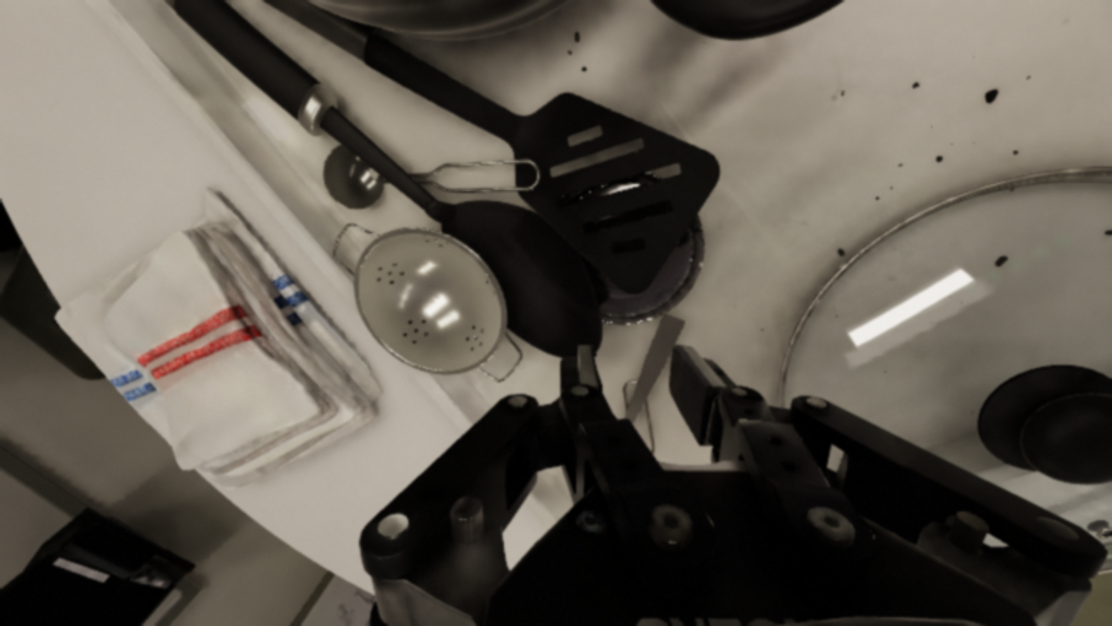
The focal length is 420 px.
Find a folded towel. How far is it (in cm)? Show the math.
Position in the image: (229, 376)
Edges: (140, 275), (290, 459)
Span in pixels = sqrt((290 - 140)^2 + (459 - 275)^2) = 237 px
Physical span ≈ 17.3 cm
Depth = focal length * physical span / span in pixels = 420 * 17.3 / 237 = 30.7 cm
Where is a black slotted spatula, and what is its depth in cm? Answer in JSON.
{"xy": [575, 116], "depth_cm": 22.9}
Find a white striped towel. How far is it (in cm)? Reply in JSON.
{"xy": [352, 364], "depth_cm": 33.1}
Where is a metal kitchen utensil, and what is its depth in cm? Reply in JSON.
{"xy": [432, 280], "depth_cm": 29.0}
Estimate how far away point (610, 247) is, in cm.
22.9
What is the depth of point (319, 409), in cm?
29.3
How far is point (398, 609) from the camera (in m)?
0.074
